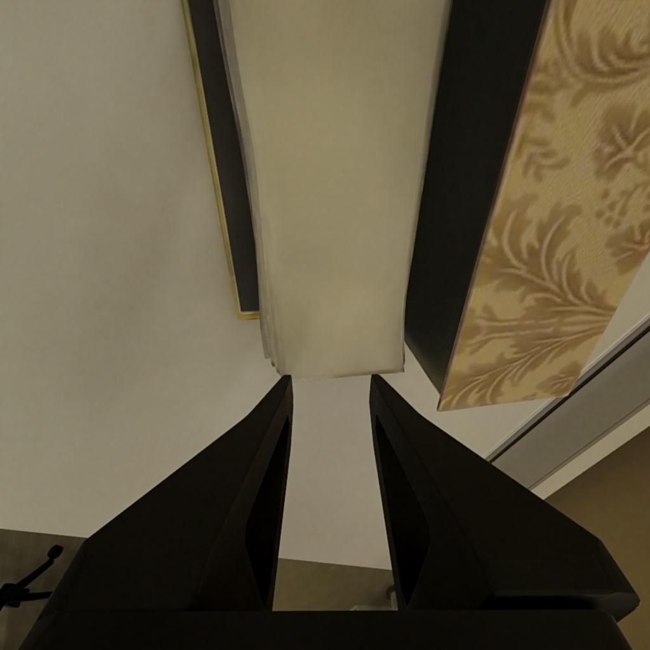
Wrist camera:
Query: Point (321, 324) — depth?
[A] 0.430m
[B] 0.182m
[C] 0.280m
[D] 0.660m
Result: B
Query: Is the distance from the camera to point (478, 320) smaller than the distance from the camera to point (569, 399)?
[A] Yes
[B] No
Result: A
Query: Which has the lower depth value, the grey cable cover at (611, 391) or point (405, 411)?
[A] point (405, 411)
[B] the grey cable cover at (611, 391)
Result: A
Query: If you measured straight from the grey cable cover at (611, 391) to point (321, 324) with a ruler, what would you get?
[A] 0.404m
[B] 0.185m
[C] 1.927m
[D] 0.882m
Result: A
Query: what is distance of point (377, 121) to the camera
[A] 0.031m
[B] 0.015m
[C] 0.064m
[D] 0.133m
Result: D
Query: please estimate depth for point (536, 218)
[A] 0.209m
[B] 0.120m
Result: B
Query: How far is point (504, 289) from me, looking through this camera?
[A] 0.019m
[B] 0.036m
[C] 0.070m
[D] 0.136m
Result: D
